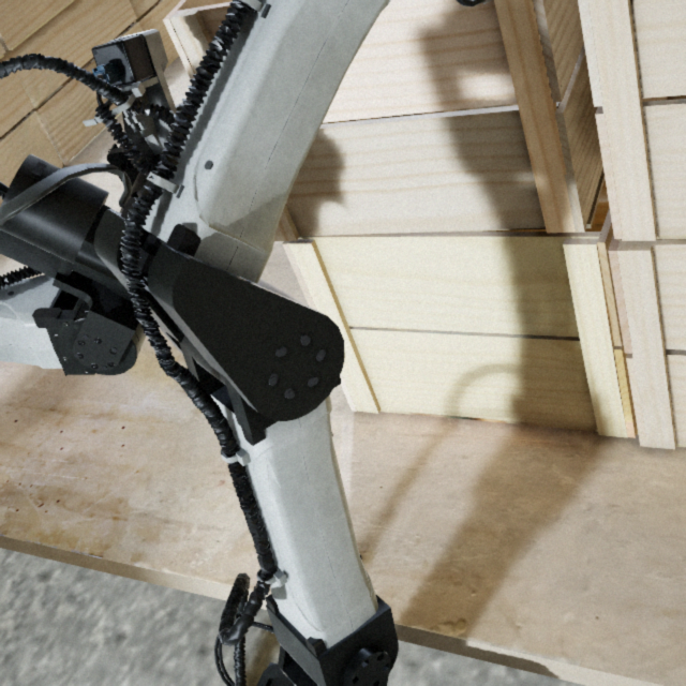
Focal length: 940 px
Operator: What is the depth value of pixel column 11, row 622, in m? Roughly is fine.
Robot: 2.06 metres
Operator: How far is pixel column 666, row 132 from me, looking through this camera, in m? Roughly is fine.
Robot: 0.66 metres
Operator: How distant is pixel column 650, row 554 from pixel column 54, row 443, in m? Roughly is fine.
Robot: 0.71 metres
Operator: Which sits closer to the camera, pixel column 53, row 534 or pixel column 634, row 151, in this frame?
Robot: Pixel column 634, row 151
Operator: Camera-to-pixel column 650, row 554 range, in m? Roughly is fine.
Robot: 0.79 metres
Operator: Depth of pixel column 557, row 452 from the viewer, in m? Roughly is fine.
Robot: 0.90 metres
